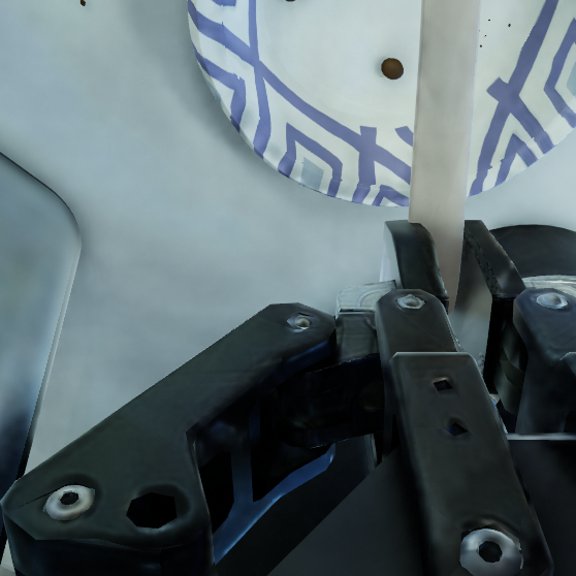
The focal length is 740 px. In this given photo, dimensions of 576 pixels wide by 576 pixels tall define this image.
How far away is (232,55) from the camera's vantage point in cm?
25.5

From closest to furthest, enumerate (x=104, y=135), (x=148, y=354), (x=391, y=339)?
(x=391, y=339), (x=104, y=135), (x=148, y=354)

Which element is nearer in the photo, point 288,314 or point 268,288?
point 288,314

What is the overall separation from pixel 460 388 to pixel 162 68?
0.230m

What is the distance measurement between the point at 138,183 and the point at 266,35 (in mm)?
90

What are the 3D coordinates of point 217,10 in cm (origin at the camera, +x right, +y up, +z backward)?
(-2.3, 9.0, -24.1)

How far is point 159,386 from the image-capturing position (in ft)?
0.337

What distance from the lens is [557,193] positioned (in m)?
0.336

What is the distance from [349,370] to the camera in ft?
0.388

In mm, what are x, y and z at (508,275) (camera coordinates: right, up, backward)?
(42, 3, -142)

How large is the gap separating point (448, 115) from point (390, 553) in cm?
9.2

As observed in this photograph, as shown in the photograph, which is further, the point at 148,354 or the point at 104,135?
the point at 148,354

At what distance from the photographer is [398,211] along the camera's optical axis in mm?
339

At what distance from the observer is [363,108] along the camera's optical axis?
0.986 ft

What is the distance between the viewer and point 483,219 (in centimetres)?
34.4

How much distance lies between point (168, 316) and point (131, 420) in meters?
0.286

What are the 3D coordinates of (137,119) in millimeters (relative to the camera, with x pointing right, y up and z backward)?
(-62, 69, -304)

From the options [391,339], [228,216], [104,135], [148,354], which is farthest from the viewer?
[148,354]

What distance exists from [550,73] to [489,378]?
0.574 ft

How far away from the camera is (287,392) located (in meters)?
0.119

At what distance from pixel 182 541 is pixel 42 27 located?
0.814 ft

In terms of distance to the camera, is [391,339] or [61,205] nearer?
[391,339]

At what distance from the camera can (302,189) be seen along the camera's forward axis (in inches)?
12.98
